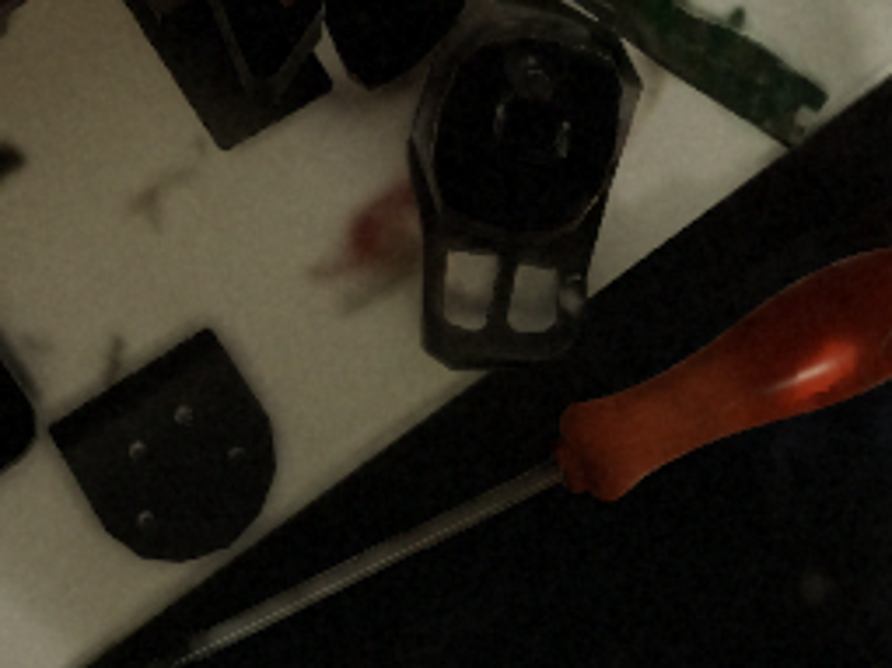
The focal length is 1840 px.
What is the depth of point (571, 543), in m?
0.420
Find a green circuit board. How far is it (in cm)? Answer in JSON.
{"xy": [732, 78], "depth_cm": 46.3}
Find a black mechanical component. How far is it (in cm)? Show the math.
Location: (554, 106)
Edge pixels: (406, 157), (604, 204)
Size in pixels = √((604 - 406)² + (204 - 157)²) = 204 px
True size ≈ 4.9 cm
Depth = focal length · true size / size in pixels = 1840 · 4.9 / 204 = 44.2 cm
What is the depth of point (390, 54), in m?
0.439
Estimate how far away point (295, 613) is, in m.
0.405
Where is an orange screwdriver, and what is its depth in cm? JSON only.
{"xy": [841, 351], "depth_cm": 41.6}
